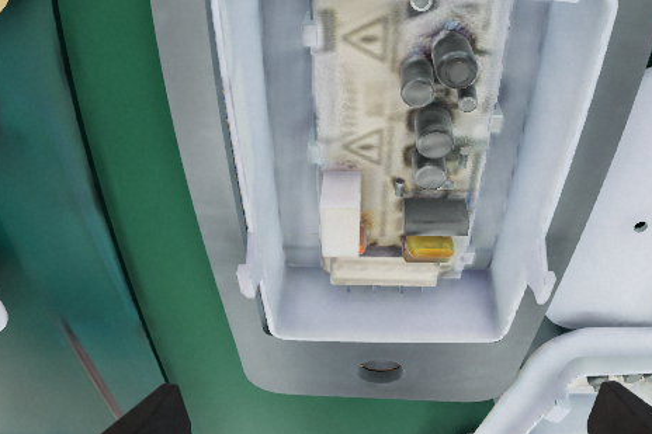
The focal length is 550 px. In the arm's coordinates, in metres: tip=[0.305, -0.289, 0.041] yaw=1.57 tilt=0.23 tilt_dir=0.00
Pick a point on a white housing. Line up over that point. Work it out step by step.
White housing: pixel (394, 217)
Going straight down, the gripper lands at: (386, 188)
Gap right in the image ≈ 0.003 m
Gap up in the image ≈ -0.011 m
Image right, in the arm's axes = (cos(yaw), sin(yaw)) = (cos(1.57), sin(1.57)) = (0.001, 1.000)
Image up, in the arm's axes = (-sin(yaw), cos(yaw)) = (-1.000, 0.001)
Move = gap right × image right + gap up × image up = 0.003 × (0.001, 1.000) + (-0.011) × (-1.000, 0.001) = (0.011, 0.003) m
New position = tip + move = (0.305, -0.289) + (0.011, 0.003) = (0.316, -0.286) m
Distance to move = √(0.011² + 0.003²) = 0.011 m
Lined up to begin with (within 0.02 m)? 0.011 < 0.02, so yes
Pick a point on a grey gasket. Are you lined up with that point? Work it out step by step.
Grey gasket: pixel (437, 367)
Going straight down, the gripper lands at: (386, 188)
Gap right in the image ≈ 0.019 m
Gap up in the image ≈ -0.063 m
Image right, in the arm's axes = (cos(yaw), sin(yaw)) = (cos(1.57), sin(1.57)) = (0.001, 1.000)
Image up, in the arm's axes = (-sin(yaw), cos(yaw)) = (-1.000, 0.001)
Move = gap right × image right + gap up × image up = 0.019 × (0.001, 1.000) + (-0.063) × (-1.000, 0.001) = (0.063, 0.019) m
New position = tip + move = (0.305, -0.289) + (0.063, 0.019) = (0.368, -0.270) m
Distance to move = √(0.063² + 0.019²) = 0.066 m
Lined up (within 0.02 m)? 0.066 ≥ 0.02, so no
